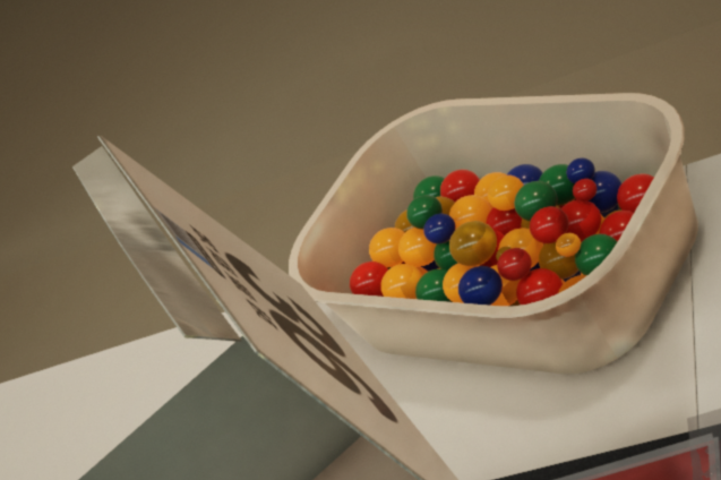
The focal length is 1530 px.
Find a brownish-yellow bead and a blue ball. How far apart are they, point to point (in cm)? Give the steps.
Brownish-yellow bead: pixel (474, 249), depth ≈ 61.2 cm
Blue ball: pixel (489, 282), depth ≈ 59.3 cm
Difference across the image ≈ 1.4 cm
Depth difference = 61.2 - 59.3 = 1.9 cm
Total distance = sqrt(difference across the image^2 + depth difference^2) = sqrt(1.4^2 + 1.9^2) = 2.4 cm
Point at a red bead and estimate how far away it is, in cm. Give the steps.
Position in the image: (551, 228)
Opposite edges: (534, 238), (563, 210)
Apparent size = sqrt((563 - 534)^2 + (238 - 210)^2) = 40 px
Actual size ≈ 1.6 cm
Depth = focal length * actual size / apparent size = 1530 * 1.6 / 40 = 61.2 cm
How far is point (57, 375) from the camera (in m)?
0.792
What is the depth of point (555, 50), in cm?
219.3
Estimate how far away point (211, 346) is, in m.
0.739
